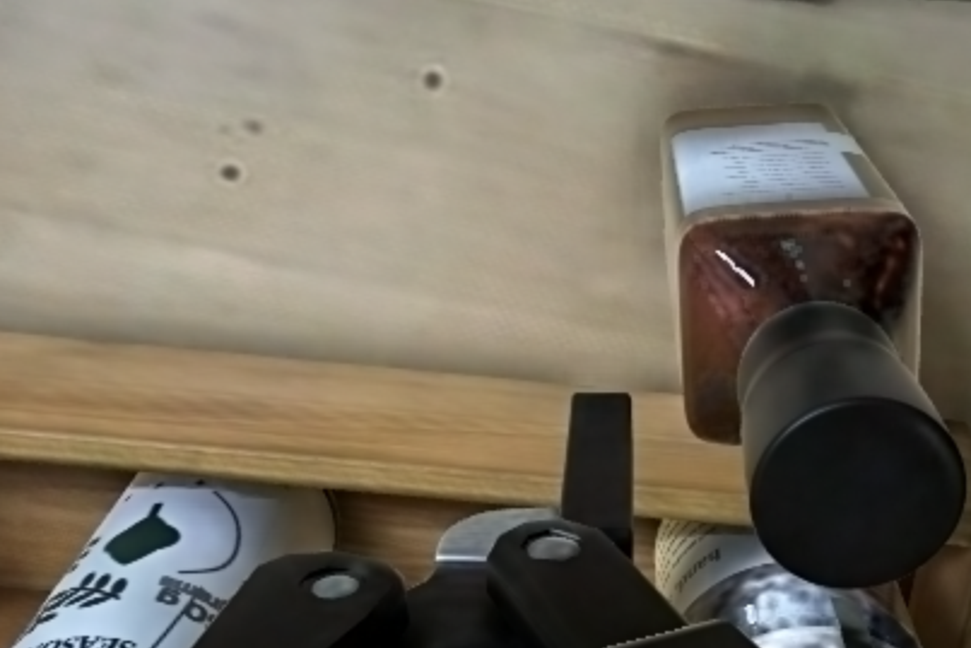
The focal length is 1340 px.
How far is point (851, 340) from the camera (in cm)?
17.9
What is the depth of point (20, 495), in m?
0.321
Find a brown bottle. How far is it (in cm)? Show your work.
Position in the image: (798, 213)
Edges: (667, 281), (922, 258)
Size in pixels = sqrt((922 - 667)^2 + (281 - 258)^2) = 256 px
Actual size: about 4.3 cm
Depth = focal length * actual size / size in pixels = 1340 * 4.3 / 256 = 22.5 cm
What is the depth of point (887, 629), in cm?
26.1
